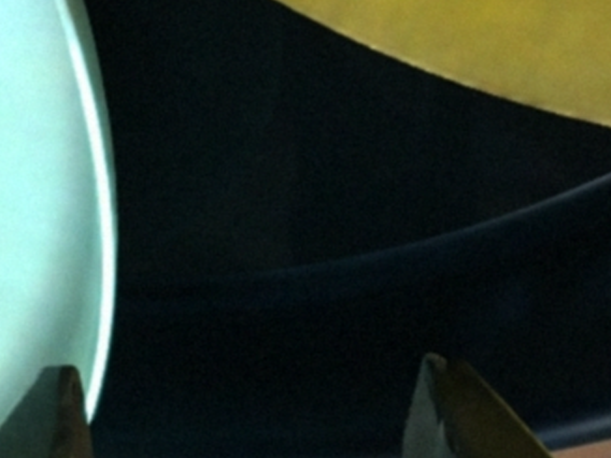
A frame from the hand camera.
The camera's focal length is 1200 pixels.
When you look at this photo, can you tell me which of the two, pixel column 473, row 406 or pixel column 167, row 195, is positioned farther away from the camera that took it?
=> That would be pixel column 167, row 195.
How far apart, point to point, are pixel column 8, row 421 and pixel column 217, row 122? (in millimeters)
=> Around 78 millimeters.
How far does pixel column 217, row 122 lie from the point of view of this shot? (in millimeters)
=> Approximately 158 millimeters.
please estimate depth for pixel column 559, row 17
(in millimeters)
=> Its depth is about 108 millimeters.
Which lies at a shorter distance from the camera: pixel column 198, row 62 or pixel column 8, row 421?
=> Pixel column 8, row 421 is closer.
Give me the depth of pixel column 36, row 25. (in millimeters)
=> Its depth is about 145 millimeters.
